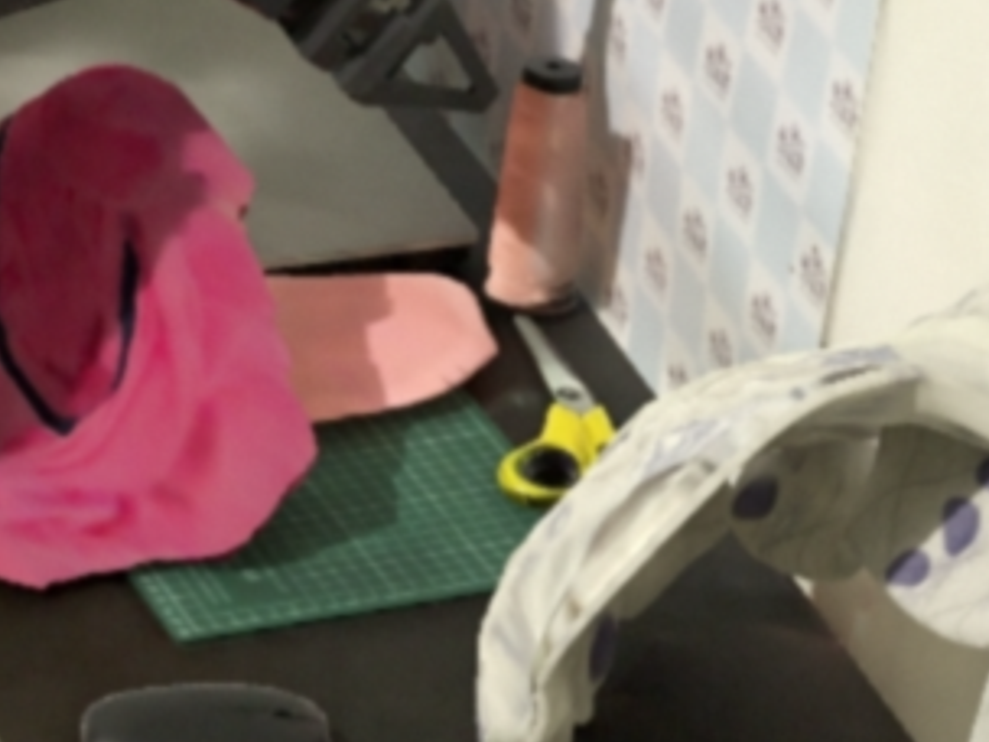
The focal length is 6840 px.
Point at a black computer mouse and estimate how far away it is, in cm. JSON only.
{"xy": [265, 740], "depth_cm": 301.8}
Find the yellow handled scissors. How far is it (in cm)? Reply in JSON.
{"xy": [567, 418], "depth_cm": 330.2}
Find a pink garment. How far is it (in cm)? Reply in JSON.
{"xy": [82, 307], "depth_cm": 325.5}
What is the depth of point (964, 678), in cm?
303.6
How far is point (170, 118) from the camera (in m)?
3.289
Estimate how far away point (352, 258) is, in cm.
343.0
